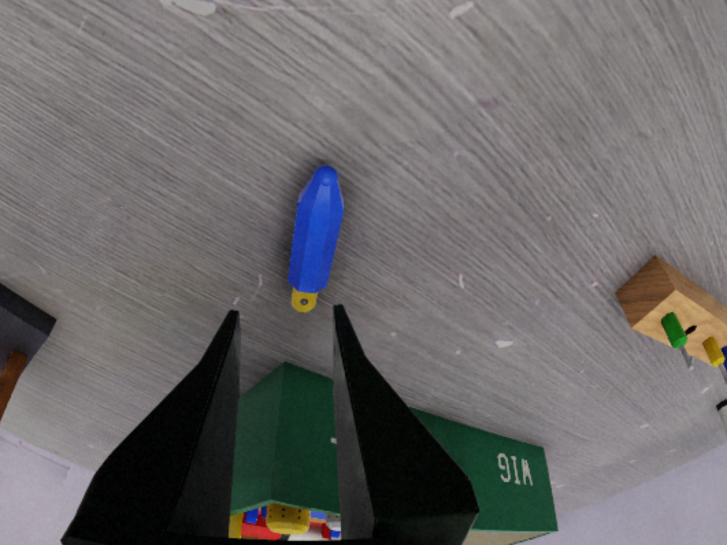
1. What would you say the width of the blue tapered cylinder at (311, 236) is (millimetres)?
17 millimetres.
